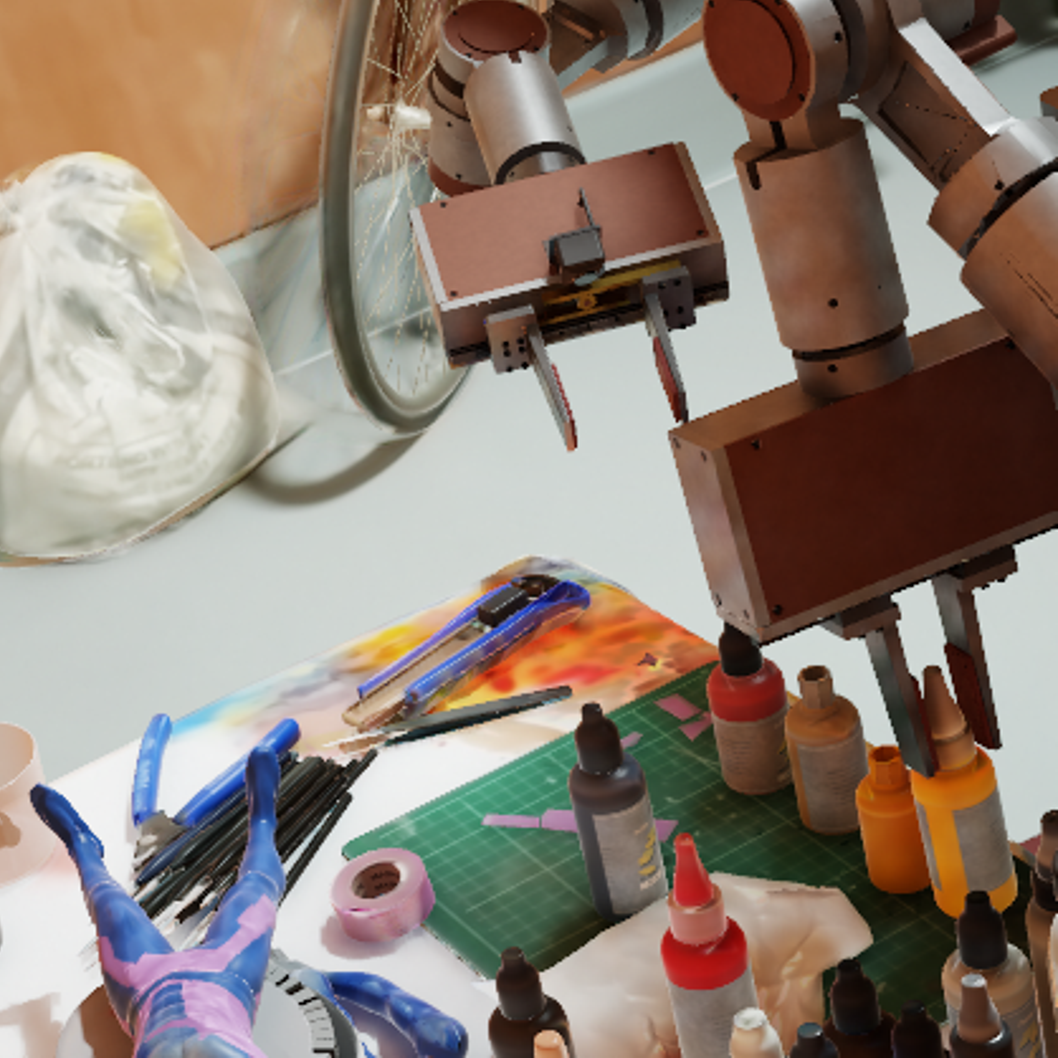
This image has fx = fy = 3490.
Q1. What gripper opening do I need for the dark grey paint bottle at column 621, row 879?
A. 0.1 feet
B. 0.2 feet
A1. A

